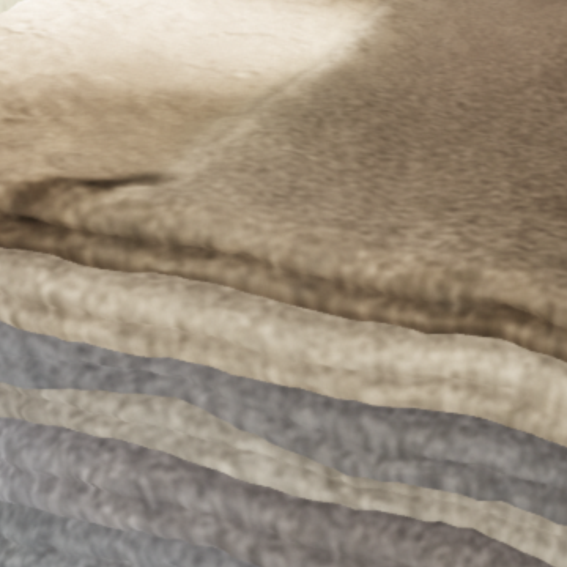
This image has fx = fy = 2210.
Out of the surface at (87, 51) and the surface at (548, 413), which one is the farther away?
The surface at (87, 51) is more distant.
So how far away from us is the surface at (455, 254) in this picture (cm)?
Roughly 52.5 centimetres.
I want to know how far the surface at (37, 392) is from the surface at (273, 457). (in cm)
The distance is about 6.7 centimetres.
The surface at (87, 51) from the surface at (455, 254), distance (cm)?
16.1 centimetres or so.
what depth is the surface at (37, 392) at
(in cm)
Somewhere near 58.2 centimetres.
